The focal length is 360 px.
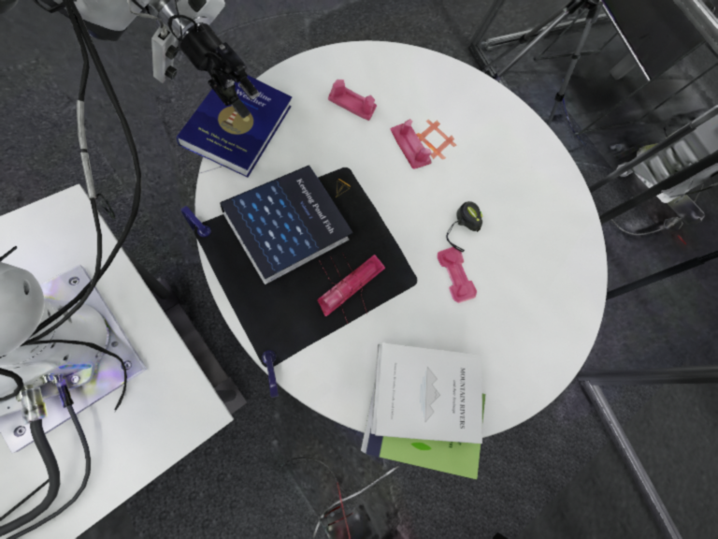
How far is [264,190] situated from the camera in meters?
0.85

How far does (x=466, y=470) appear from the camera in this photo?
76.8 centimetres

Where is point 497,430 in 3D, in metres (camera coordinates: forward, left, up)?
(0.856, -0.331, -0.384)

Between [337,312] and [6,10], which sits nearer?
[6,10]

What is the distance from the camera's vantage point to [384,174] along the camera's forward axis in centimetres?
100.3

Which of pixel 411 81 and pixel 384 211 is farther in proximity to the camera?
pixel 411 81

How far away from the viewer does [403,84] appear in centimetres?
112.3

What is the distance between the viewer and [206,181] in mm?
874

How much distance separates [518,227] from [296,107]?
28.51 inches

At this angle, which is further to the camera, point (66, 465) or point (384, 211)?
point (384, 211)

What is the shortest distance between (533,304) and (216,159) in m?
0.91

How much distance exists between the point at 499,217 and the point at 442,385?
54.0 centimetres

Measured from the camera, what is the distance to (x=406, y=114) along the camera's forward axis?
3.570 feet

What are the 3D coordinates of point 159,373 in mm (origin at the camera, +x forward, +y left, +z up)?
(704, 391, -204)

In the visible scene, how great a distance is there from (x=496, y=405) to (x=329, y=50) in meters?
1.11

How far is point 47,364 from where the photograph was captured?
1.865 ft

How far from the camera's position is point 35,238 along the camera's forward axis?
0.73 meters

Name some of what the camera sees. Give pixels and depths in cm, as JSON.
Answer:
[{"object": "black tape measure", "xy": [468, 220], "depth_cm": 98.4}, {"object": "white book", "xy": [410, 377], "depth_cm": 76.3}, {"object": "pink bracket", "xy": [351, 101], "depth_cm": 103.4}, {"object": "dark book", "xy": [273, 210], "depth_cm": 83.7}, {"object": "black mat", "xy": [294, 318], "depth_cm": 82.1}]
